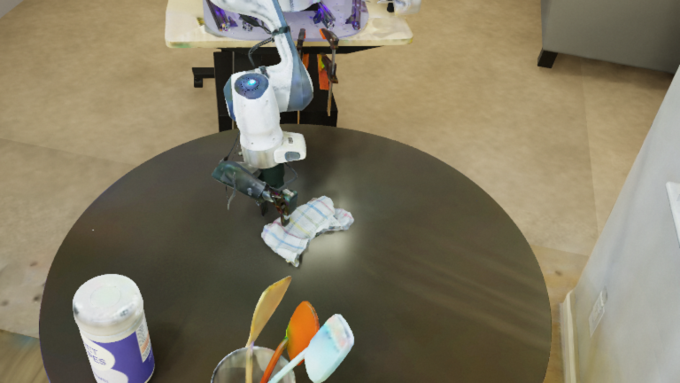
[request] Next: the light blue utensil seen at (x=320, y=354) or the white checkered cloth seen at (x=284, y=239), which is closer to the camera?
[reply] light blue utensil
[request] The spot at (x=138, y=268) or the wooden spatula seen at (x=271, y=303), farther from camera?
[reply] spot at (x=138, y=268)
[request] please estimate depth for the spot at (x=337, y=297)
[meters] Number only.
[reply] 1.39
